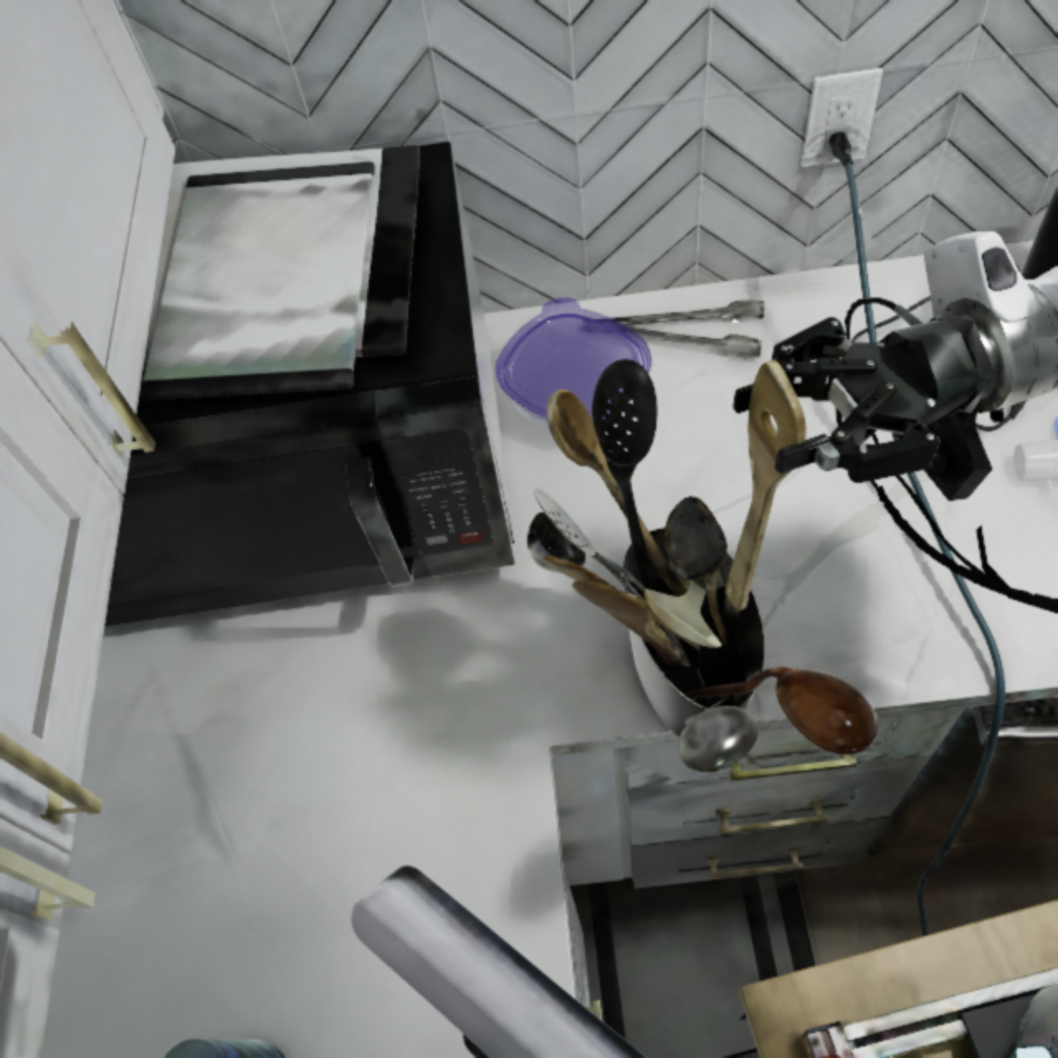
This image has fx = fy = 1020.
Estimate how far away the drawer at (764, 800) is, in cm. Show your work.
True size ≈ 38.4 cm
Edges: (628, 814), (909, 787)
Apparent size = sqrt((909 - 628)^2 + (814 - 787)^2) = 282 px
Depth = focal length * true size / apparent size = 1020 * 38.4 / 282 = 138.9 cm
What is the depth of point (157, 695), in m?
1.17
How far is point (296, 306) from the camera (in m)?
0.98
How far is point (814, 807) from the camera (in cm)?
140.5
